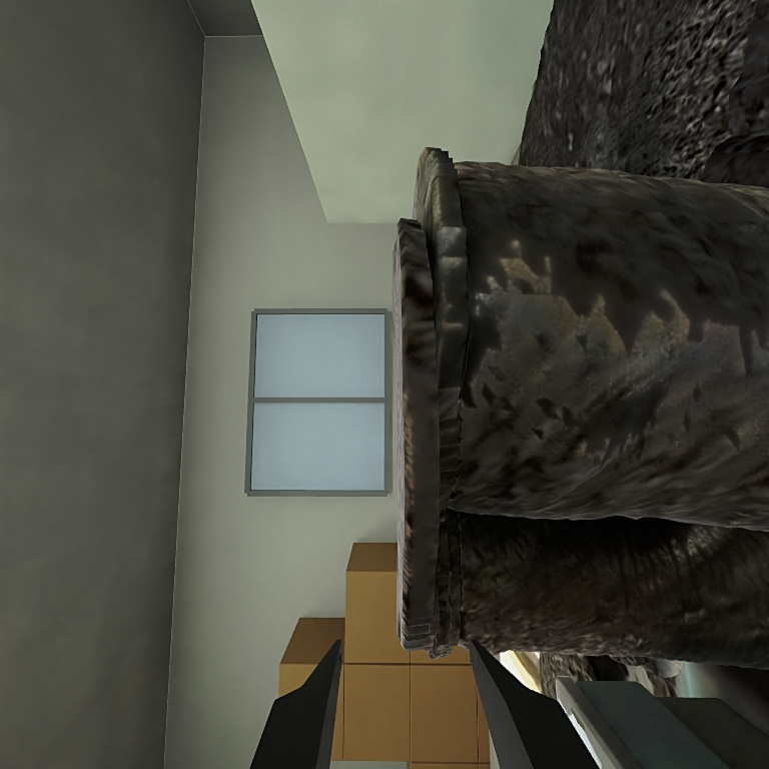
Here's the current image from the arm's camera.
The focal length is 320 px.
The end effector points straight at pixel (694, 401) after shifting 114 millimetres to the right and 85 millimetres up.
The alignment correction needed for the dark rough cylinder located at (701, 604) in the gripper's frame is 284 millimetres to the right and 84 millimetres down.
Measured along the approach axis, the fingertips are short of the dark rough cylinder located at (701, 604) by 200 millimetres.
